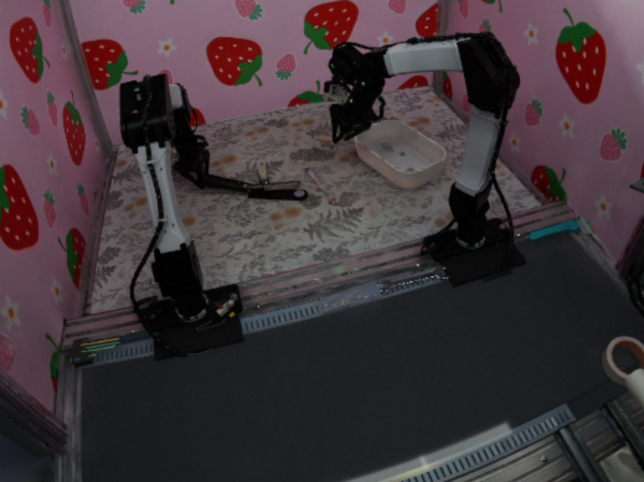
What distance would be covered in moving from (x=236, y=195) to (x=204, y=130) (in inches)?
15.01

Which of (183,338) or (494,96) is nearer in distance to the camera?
(494,96)

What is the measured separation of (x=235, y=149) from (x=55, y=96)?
55.5 centimetres

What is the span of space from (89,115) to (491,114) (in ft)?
3.999

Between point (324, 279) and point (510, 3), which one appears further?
point (510, 3)

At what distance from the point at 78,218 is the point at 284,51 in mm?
817

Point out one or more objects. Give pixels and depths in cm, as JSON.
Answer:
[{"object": "plastic tray", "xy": [395, 135], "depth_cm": 125.7}, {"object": "black stapler", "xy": [252, 192], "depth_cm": 112.5}]

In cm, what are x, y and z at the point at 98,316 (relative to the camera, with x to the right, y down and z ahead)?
(-48.7, 17.0, 88.6)

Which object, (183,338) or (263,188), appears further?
(263,188)

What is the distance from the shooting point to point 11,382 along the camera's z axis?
0.574m

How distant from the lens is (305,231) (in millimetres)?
1035

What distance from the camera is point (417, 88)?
1509 mm

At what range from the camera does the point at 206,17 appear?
3.990 feet

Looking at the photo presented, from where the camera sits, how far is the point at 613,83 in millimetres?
750

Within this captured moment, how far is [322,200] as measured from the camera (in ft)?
3.636

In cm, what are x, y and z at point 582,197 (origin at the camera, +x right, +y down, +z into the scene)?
(63.1, -9.7, 95.4)

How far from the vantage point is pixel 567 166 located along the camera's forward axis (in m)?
0.980

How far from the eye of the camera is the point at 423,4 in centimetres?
133.6
